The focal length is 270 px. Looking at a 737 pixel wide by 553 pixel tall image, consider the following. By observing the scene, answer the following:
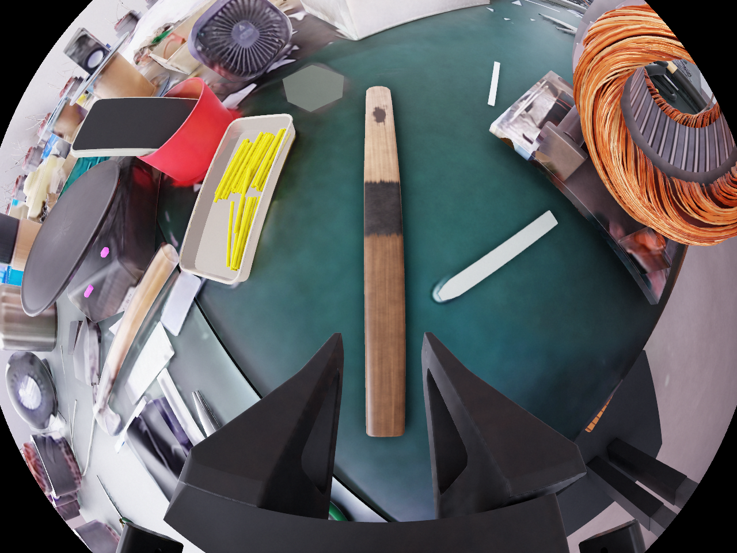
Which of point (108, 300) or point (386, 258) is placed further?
point (108, 300)

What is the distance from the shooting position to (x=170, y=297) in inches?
8.17

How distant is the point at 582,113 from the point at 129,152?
0.346 meters

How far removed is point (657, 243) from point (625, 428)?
95.1 cm

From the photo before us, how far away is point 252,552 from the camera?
2.3cm

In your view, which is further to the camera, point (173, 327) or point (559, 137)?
point (173, 327)

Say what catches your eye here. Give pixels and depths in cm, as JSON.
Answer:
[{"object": "small purple fan", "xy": [243, 25], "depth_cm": 18.3}, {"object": "brown wooden stick", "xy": [385, 176], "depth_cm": 18.5}]

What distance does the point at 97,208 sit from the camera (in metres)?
0.161

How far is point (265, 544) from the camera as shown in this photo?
2.5cm

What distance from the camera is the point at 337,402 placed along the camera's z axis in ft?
0.308

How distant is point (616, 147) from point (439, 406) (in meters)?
0.153

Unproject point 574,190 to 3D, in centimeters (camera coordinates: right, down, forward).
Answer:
(14.7, -6.1, 14.5)

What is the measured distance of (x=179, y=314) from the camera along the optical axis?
20.3cm

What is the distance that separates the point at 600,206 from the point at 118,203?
42.9cm

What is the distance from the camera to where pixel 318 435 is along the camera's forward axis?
8.4 centimetres

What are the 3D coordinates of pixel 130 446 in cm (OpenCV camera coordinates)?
(-26.3, 18.7, 17.0)

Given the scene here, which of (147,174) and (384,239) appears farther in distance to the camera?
(147,174)

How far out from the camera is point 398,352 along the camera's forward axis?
0.168 m
